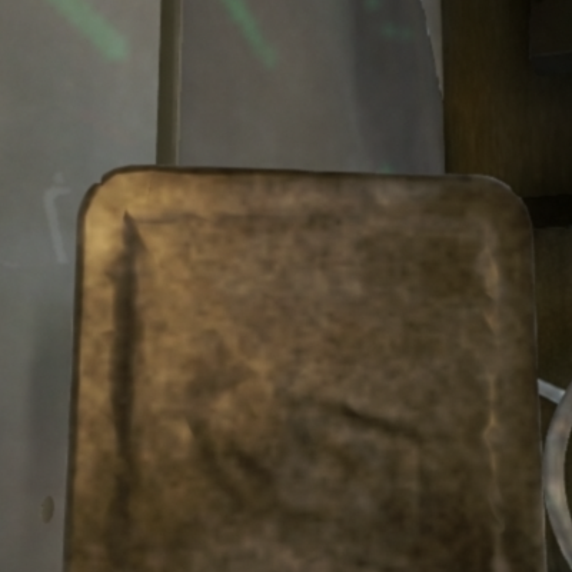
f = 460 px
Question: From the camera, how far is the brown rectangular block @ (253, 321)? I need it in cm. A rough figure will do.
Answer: 5 cm

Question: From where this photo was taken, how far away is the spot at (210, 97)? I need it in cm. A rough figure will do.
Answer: 18 cm

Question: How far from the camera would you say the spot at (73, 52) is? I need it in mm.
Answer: 124 mm

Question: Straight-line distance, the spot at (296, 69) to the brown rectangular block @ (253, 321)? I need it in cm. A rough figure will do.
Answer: 24 cm

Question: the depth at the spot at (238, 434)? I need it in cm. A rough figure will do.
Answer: 5 cm

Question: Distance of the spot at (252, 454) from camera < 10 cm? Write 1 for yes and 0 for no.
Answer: 1

